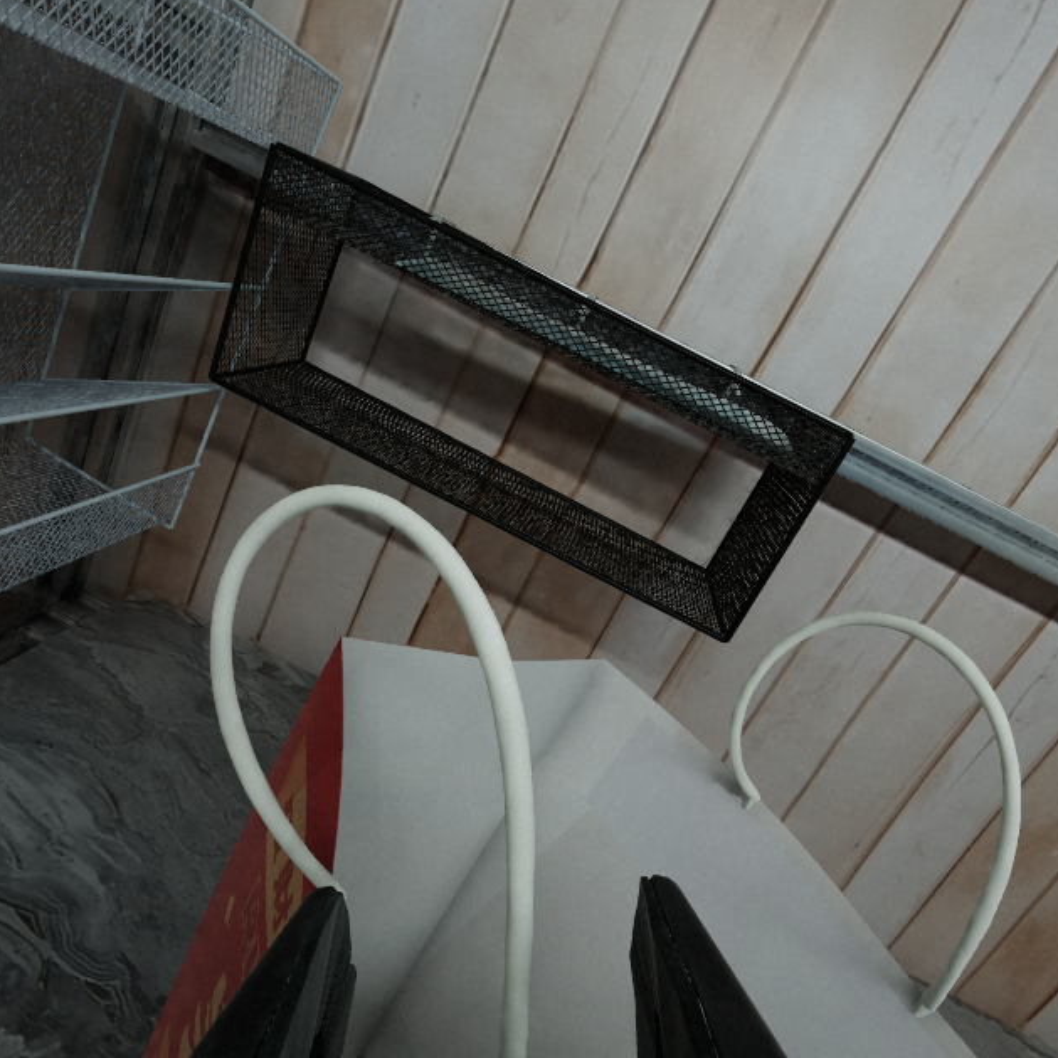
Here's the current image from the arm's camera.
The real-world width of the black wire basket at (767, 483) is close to 13.4 centimetres.
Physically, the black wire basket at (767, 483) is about 34.4 centimetres in length.
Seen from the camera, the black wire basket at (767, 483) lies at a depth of 45.2 centimetres.
